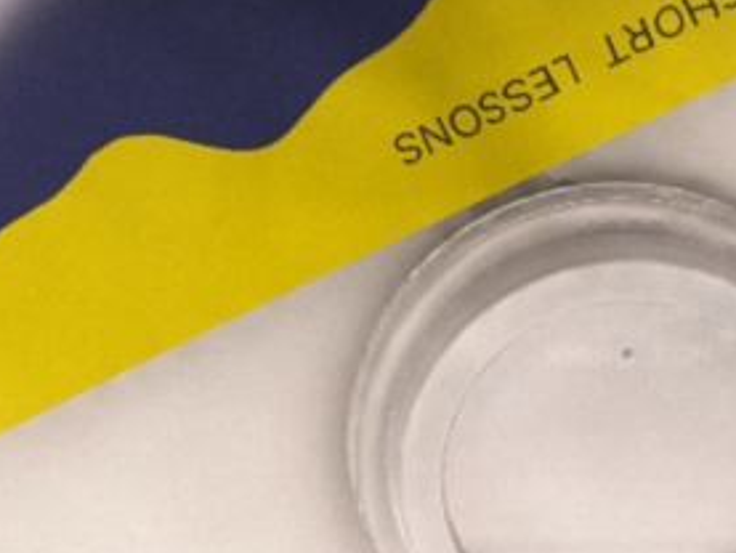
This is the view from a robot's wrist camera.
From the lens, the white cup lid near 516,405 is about 25.1 cm away.
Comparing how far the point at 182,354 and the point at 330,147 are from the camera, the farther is the point at 182,354.
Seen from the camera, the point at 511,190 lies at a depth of 26.1 cm.
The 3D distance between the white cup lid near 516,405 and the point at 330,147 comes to 6.0 cm.
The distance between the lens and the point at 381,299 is 26.7 cm.
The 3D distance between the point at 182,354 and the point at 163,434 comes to 1.5 cm.
